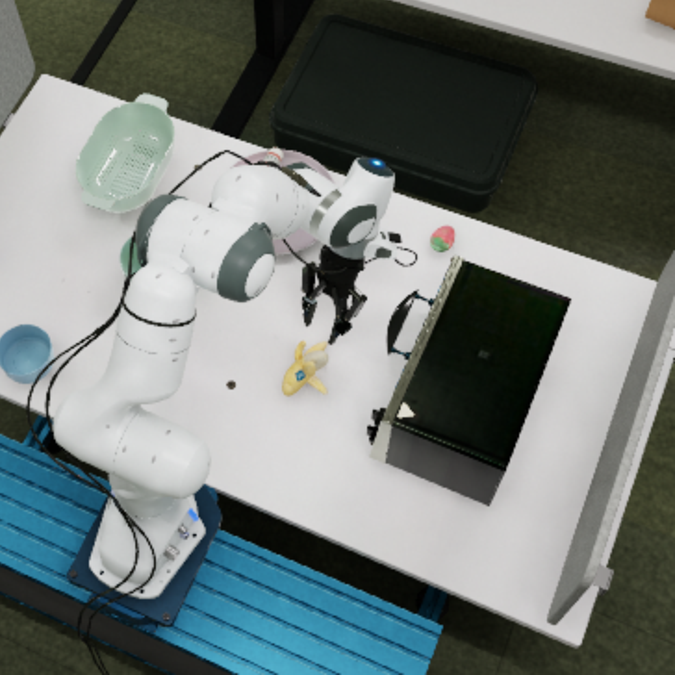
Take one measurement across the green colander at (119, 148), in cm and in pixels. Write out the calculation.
True span ≈ 18.7 cm
Edges: (90, 134), (164, 171)
Span in the image = √((164 - 90)² + (171 - 134)²) = 83 px
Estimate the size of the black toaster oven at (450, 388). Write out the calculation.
True span ≈ 40.5 cm
Edges: (417, 476), (495, 270)
Span in the image = √((495 - 417)² + (476 - 270)²) = 220 px
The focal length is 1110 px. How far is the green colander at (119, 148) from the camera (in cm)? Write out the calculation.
Depth = focal length · true span / span in the image = 1110 · 18.7 / 83 = 250.1 cm
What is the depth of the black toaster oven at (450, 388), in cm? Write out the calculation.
Depth = focal length · true span / span in the image = 1110 · 40.5 / 220 = 204.3 cm
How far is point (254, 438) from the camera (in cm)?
216.3
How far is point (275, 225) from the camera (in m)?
1.657
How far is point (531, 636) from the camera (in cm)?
250.6
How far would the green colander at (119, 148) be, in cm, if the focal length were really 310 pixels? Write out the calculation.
Depth = focal length · true span / span in the image = 310 · 18.7 / 83 = 69.8 cm
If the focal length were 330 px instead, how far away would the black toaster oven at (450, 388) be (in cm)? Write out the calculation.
Depth = focal length · true span / span in the image = 330 · 40.5 / 220 = 60.8 cm
